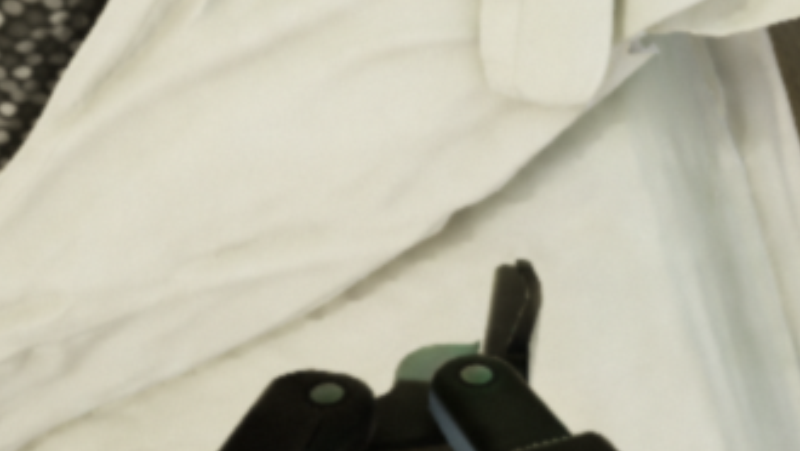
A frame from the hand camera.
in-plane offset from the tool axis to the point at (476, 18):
59 mm to the left and 17 mm up
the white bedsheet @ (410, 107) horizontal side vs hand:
left
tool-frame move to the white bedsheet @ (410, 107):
88 mm to the left, 21 mm down and 236 mm forward
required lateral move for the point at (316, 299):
left
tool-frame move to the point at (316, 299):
142 mm to the left, 123 mm down and 258 mm forward
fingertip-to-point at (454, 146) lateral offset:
70 mm to the left
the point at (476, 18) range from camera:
388 mm
